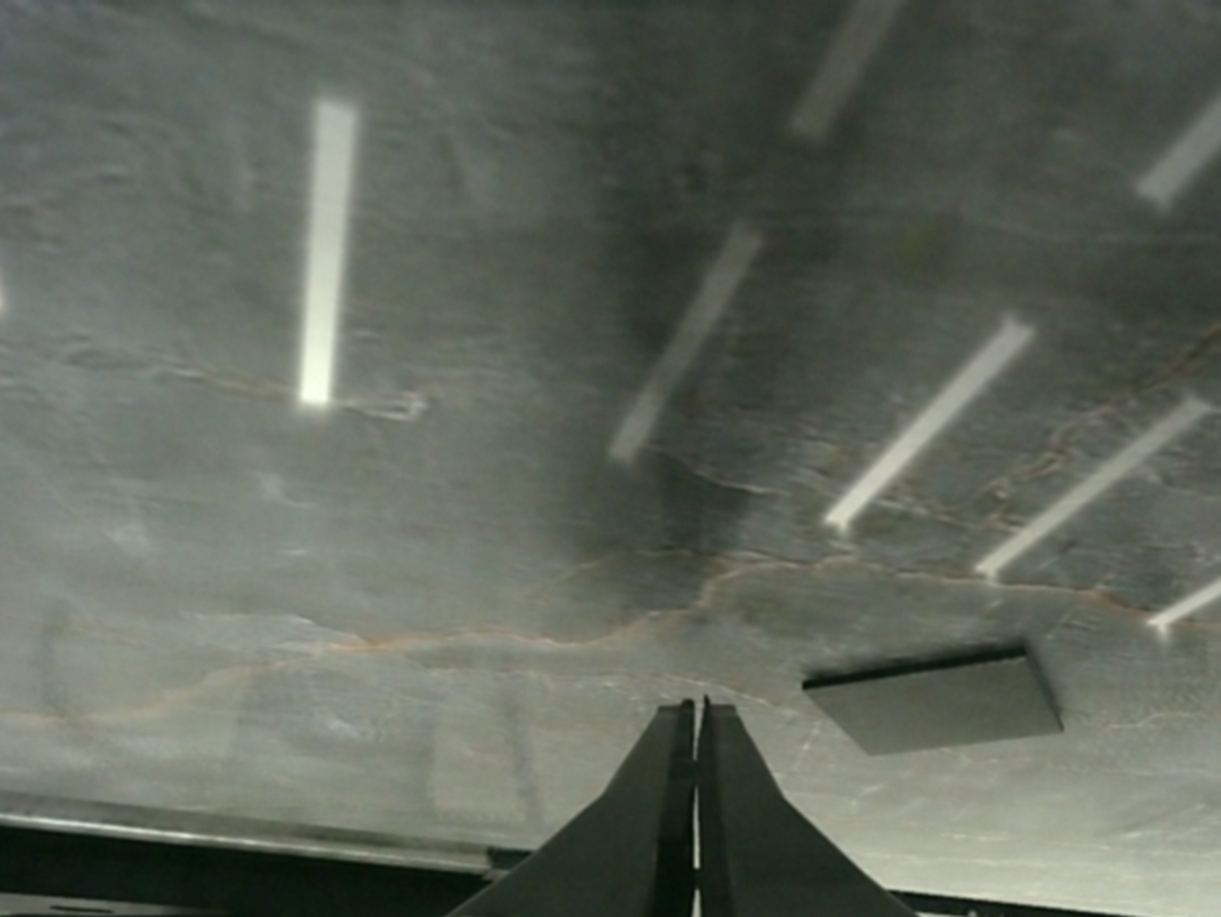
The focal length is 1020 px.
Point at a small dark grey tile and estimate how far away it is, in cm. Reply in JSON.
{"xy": [992, 691], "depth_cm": 16.6}
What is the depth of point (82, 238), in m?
0.087
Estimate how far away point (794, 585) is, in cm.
14.0
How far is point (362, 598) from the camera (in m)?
0.146
